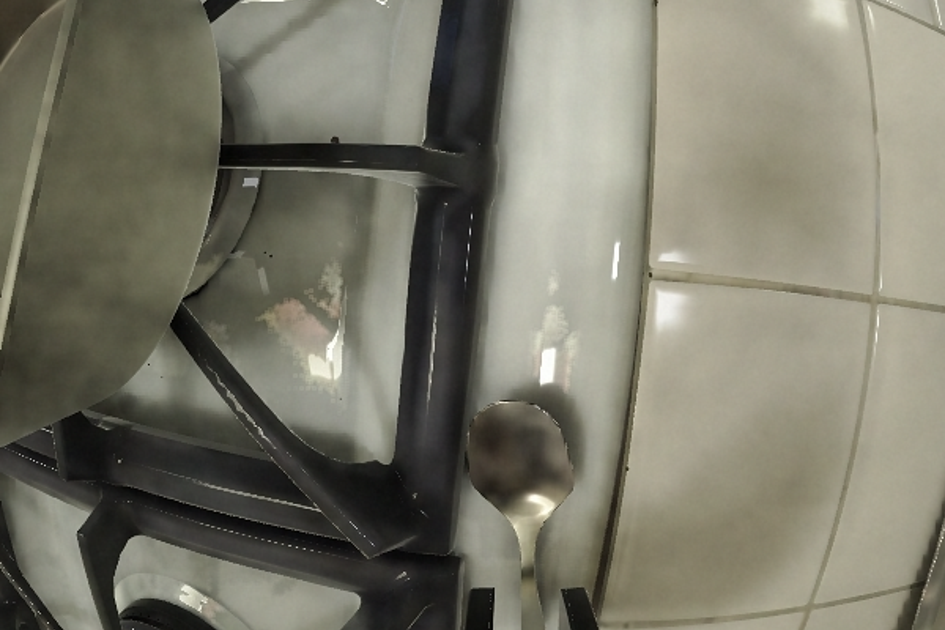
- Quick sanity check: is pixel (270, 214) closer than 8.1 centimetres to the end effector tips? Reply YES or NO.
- NO
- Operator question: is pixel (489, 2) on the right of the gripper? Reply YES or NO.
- NO
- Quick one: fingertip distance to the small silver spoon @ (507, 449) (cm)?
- about 4.9 centimetres
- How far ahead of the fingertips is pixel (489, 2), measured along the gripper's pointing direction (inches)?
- about 0.4 inches
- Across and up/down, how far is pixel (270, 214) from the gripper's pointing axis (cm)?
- left: 8.9 centimetres and up: 11.7 centimetres
